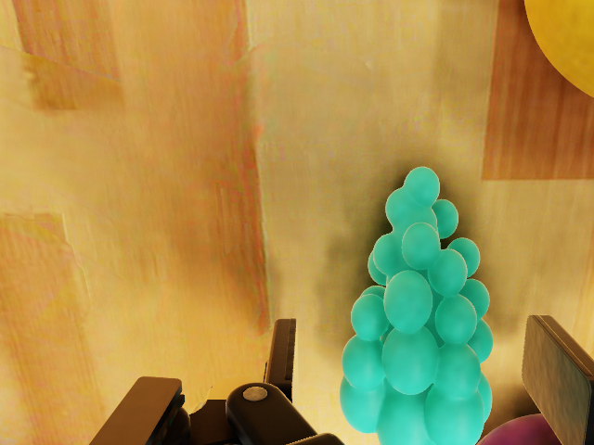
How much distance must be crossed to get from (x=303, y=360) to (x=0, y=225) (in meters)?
0.101

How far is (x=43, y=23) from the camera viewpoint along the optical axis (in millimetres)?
150

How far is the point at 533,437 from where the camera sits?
0.166m

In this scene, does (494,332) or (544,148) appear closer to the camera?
(544,148)

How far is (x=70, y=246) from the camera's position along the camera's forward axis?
0.582 feet

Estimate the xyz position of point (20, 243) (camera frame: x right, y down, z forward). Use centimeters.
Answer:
(-8.4, 0.6, 17.9)

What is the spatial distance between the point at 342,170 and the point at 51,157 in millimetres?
82

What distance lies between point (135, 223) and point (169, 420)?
76 millimetres

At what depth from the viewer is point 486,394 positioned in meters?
0.154

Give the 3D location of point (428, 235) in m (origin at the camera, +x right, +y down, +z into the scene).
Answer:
(0.032, 0.003, 0.142)

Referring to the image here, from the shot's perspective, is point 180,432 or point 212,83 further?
point 212,83

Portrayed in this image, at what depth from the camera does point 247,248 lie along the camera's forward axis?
17.2 cm

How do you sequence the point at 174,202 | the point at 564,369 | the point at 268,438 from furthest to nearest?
the point at 174,202 > the point at 564,369 > the point at 268,438

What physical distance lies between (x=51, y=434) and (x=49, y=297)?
0.195ft

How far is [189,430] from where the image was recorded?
113 mm

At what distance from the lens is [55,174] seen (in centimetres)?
16.8

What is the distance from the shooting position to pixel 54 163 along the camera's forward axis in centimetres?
16.6
